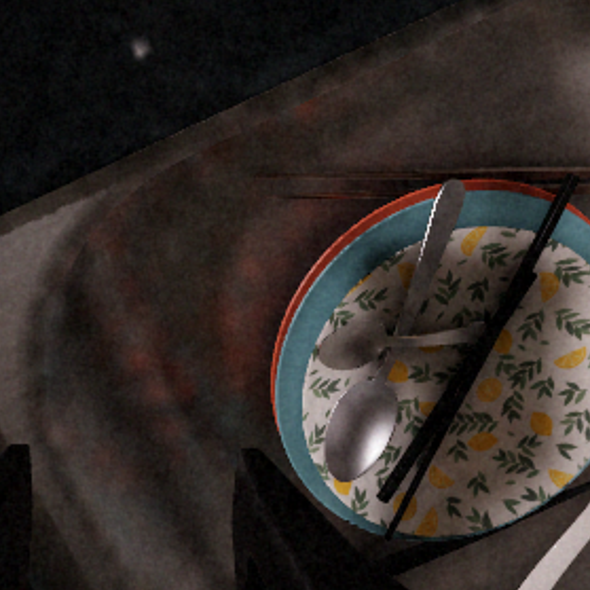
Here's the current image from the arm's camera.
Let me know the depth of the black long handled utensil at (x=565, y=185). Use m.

0.458m

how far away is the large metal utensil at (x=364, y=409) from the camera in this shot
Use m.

0.484m

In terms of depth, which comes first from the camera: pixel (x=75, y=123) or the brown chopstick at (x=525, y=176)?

pixel (x=75, y=123)

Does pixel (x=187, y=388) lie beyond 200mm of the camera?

yes

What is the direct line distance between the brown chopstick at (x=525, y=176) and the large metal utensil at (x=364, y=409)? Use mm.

165mm

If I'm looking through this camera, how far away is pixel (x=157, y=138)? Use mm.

189mm

